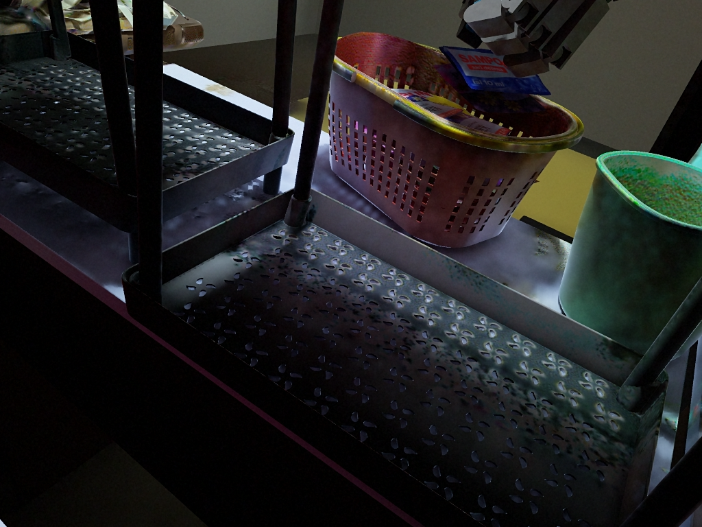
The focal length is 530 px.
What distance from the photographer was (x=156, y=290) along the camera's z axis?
36.8 cm

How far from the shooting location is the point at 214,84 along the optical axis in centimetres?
77.1

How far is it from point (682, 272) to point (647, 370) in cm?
7.4

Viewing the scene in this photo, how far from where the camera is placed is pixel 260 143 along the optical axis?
0.546m

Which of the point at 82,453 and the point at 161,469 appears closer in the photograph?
the point at 161,469

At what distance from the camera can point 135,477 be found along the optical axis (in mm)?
1000

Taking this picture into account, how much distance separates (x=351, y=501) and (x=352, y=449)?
90 mm

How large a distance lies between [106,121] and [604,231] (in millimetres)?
464

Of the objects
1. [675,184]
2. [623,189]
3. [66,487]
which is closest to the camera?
[623,189]

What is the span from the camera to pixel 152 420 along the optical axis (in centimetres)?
49.4

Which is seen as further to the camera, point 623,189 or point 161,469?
point 161,469

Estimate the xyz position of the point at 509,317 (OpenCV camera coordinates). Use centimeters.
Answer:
(13.2, 4.5, 43.9)

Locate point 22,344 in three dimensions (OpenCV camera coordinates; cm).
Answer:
(-38.5, 9.5, 61.7)

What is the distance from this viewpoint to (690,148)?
974 mm

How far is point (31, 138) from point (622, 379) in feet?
1.747

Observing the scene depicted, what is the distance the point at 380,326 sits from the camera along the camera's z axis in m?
0.411

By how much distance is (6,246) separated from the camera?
0.525 meters
